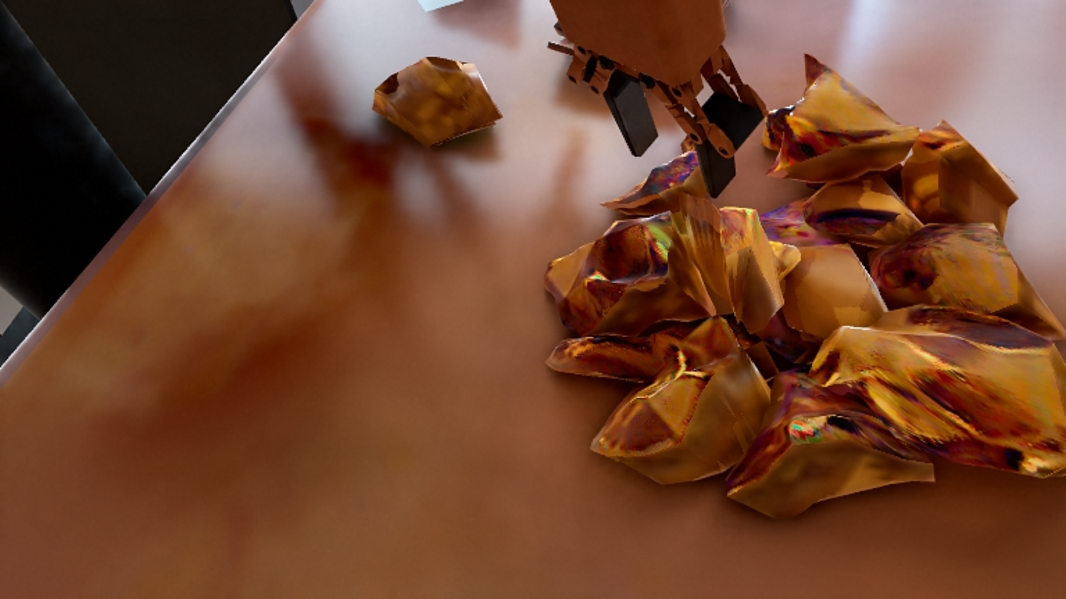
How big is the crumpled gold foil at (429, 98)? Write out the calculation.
Real span: about 6.2 cm
Endpoints: (412, 65), (450, 138)
Span in pixels = sqrt((450 - 412)^2 + (138 - 65)^2) = 82 px
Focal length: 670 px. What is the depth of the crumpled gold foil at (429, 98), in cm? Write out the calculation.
Distance = focal length * real span / span in pixels = 670 * 6.2 / 82 = 50.7 cm
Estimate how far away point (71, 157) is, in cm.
57.7
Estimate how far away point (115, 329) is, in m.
0.423
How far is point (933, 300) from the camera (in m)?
0.358
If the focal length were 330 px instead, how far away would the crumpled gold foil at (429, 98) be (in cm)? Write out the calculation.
Distance = focal length * real span / span in pixels = 330 * 6.2 / 82 = 25.0 cm
